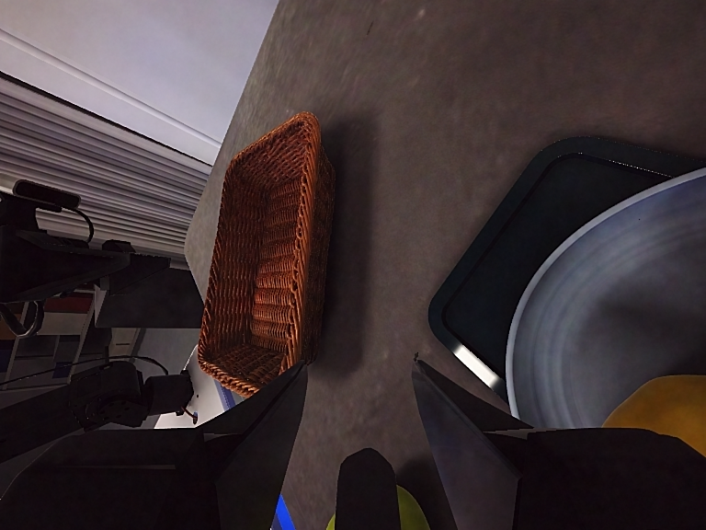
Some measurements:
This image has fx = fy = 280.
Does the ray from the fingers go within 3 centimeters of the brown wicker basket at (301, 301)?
no

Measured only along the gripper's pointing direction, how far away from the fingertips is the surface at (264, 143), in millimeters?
approximately 248 millimeters

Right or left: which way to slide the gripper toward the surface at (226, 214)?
left

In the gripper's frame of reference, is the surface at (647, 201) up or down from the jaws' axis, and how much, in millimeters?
76 millimeters up

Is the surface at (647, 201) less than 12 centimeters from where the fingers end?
no

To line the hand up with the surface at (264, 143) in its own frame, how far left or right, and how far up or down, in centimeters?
11.2 centimeters left, 15.1 centimeters up

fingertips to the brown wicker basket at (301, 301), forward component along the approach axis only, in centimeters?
approximately 11.9 centimeters

